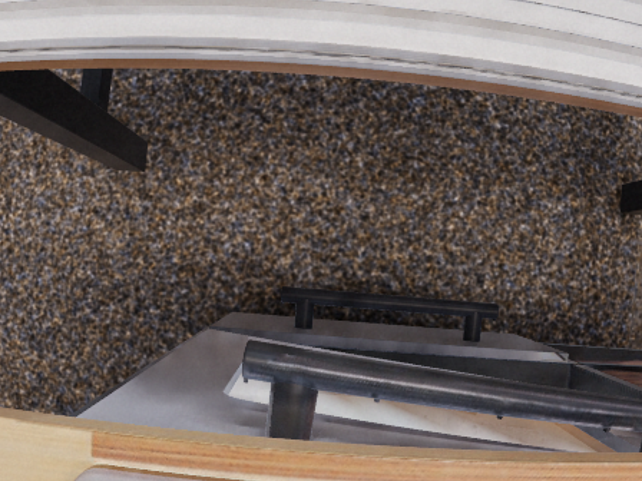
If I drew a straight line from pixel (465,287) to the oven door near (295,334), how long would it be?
approx. 26.1 centimetres
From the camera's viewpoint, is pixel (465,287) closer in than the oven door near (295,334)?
no
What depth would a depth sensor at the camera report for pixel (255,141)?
approx. 70.9 centimetres
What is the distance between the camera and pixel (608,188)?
approx. 71.5 centimetres
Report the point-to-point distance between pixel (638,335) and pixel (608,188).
approx. 18.4 centimetres
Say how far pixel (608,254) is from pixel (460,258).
approx. 18.6 centimetres
